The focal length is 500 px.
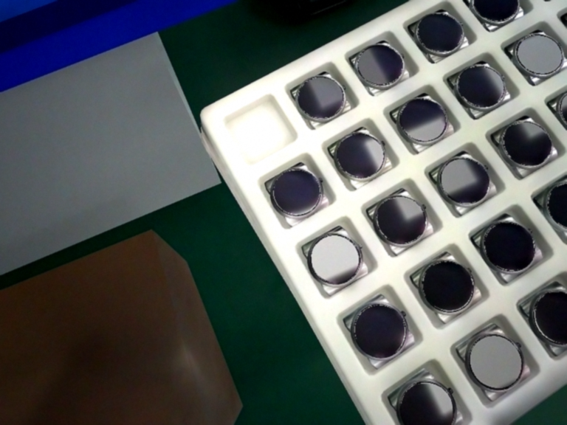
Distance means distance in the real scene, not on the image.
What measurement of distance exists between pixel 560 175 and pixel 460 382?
210mm

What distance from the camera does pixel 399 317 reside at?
430 millimetres

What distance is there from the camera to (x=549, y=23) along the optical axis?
497 millimetres

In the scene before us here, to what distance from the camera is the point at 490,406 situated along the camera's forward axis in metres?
0.411

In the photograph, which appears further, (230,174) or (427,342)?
(230,174)

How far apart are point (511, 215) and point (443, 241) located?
7.4 cm

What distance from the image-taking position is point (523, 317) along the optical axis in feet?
1.438

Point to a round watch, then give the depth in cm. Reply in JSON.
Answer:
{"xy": [389, 335], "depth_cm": 42.6}

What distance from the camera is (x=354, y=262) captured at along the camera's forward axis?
0.442m

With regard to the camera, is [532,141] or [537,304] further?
[532,141]

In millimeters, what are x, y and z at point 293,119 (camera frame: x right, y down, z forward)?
(9, -89, 477)

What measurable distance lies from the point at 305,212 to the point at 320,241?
0.030m

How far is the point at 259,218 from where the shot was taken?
45.3 centimetres

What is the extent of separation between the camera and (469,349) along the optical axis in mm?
422

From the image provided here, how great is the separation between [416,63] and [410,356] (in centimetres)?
27.7

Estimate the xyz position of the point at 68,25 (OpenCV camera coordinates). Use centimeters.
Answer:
(-21.5, -18.7, 49.9)

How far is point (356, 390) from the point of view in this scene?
0.414 metres

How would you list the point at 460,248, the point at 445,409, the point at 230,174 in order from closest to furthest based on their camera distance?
the point at 445,409
the point at 460,248
the point at 230,174
